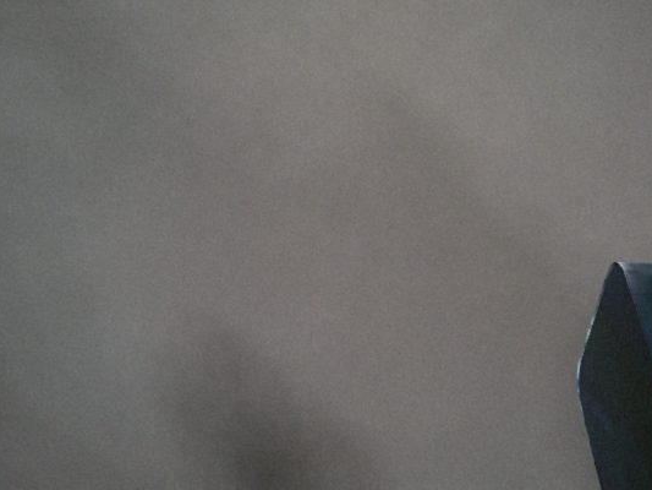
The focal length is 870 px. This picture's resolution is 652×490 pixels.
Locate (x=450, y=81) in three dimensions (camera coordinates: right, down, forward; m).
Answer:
(0.021, -0.028, 0.149)

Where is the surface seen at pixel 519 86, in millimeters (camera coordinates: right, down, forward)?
(33, -27, 148)

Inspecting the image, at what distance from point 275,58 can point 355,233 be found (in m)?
0.03

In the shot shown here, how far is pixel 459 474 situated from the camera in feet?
0.47

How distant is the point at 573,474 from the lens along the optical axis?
14.1cm

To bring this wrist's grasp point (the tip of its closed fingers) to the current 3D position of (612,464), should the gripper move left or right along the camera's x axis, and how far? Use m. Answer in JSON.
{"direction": "right", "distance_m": 0.034}

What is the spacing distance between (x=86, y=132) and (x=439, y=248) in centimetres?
6.4

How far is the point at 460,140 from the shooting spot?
148 mm

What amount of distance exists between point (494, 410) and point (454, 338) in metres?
0.01

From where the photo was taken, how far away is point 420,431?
5.64 inches

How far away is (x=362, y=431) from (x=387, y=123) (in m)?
0.05

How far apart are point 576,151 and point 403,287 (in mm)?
37

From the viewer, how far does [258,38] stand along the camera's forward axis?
0.15 metres

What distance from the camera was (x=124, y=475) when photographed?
14.5 cm

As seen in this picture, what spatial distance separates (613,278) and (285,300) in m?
0.07

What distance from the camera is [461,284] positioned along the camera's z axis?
145 millimetres

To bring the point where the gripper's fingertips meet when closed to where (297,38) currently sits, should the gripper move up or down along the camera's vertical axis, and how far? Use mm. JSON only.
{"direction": "up", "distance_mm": 40}

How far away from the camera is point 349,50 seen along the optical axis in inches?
5.91

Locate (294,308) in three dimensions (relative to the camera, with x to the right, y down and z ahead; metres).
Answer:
(-0.005, 0.011, 0.146)

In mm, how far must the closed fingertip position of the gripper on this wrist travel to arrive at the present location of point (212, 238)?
49

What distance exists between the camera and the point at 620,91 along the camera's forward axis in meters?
0.15

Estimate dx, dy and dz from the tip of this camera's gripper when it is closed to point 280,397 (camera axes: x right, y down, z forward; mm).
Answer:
(-3, 22, 43)
